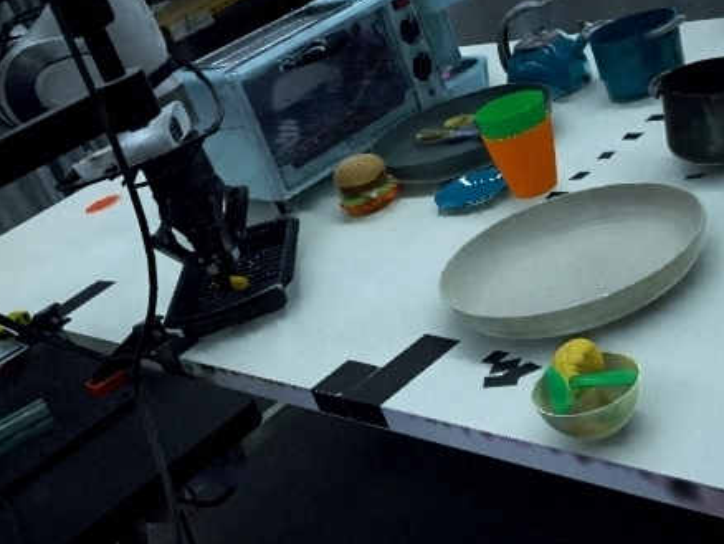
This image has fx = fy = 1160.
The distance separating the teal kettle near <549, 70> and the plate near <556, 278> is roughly 0.6 m.
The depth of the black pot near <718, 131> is 1.1 m.
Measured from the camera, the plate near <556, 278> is 1.1 m away.
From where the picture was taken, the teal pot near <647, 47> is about 1.4 m away.
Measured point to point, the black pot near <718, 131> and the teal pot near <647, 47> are 0.3 m apart.
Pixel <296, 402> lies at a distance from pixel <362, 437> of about 1.4 m.
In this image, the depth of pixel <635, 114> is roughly 1.4 m.
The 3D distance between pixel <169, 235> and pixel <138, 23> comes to 0.2 m.
